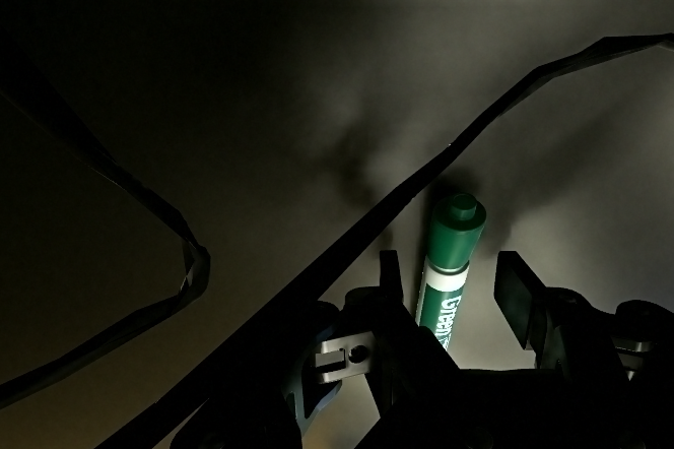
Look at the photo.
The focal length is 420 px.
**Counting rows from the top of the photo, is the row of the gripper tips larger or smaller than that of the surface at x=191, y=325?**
smaller

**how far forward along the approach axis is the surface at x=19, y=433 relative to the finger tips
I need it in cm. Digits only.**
11.0

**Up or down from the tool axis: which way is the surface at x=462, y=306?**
down

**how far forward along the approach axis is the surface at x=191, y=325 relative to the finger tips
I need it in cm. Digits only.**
3.3

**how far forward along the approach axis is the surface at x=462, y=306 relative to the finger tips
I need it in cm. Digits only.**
2.6

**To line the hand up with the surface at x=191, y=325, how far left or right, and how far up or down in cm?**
12.4 left / 4.7 down

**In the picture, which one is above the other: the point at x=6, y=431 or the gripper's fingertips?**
the gripper's fingertips

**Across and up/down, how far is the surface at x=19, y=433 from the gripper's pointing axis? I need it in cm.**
31.8 left / 20.0 down

